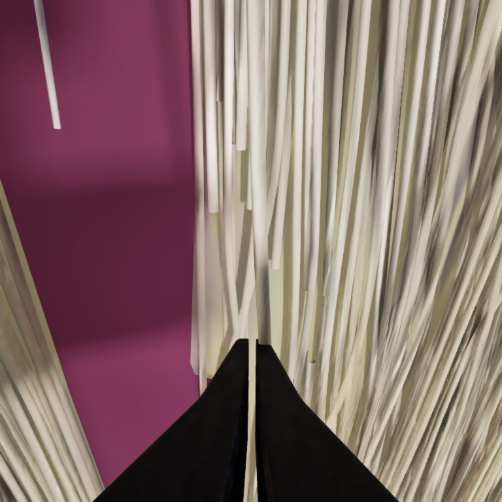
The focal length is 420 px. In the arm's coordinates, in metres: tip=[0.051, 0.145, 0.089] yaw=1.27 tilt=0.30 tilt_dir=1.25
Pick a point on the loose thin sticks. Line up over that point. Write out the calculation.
Loose thin sticks: pixel (47, 55)
Going straight down, the gripper lands at: (210, 257)
Offset right in the picture ~ -0.043 m
Offset up in the picture ~ 0.071 m
Picture right, in the arm's axes = (cos(yaw), sin(yaw)) = (cos(1.27), sin(1.27)) = (0.296, 0.955)
Picture up, in the arm's axes = (-sin(yaw), cos(yaw)) = (-0.955, 0.296)
Move = offset right * picture right + offset up * picture up = -0.043 * (0.296, 0.955) + 0.071 * (-0.955, 0.296) = (-0.081, -0.020) m
New position = tip + move = (0.051, 0.145) + (-0.081, -0.020) = (-0.030, 0.125) m
Distance to move = sqrt((-0.081)**2 + (-0.020)**2) = 0.083 m
Lined up before the move (within 0.02 m)? 0.083 >= 0.02, so no
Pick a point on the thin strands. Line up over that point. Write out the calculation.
Thin strands: pixel (416, 148)
Going straight down, the gripper lands at: (210, 257)
Offset right in the picture ~ 0.071 m
Offset up in the picture ~ 0.042 m
Picture right, in the arm's axes = (cos(yaw), sin(yaw)) = (cos(1.27), sin(1.27)) = (0.296, 0.955)
Picture up, in the arm's axes = (-sin(yaw), cos(yaw)) = (-0.955, 0.296)
Move = offset right * picture right + offset up * picture up = 0.071 * (0.296, 0.955) + 0.042 * (-0.955, 0.296) = (-0.019, 0.080) m
New position = tip + move = (0.051, 0.145) + (-0.019, 0.080) = (0.032, 0.225) m
Distance to move = sqrt((-0.019)**2 + 0.080**2) = 0.082 m
Lined up before the move (within 0.02 m)? 0.082 >= 0.02, so no
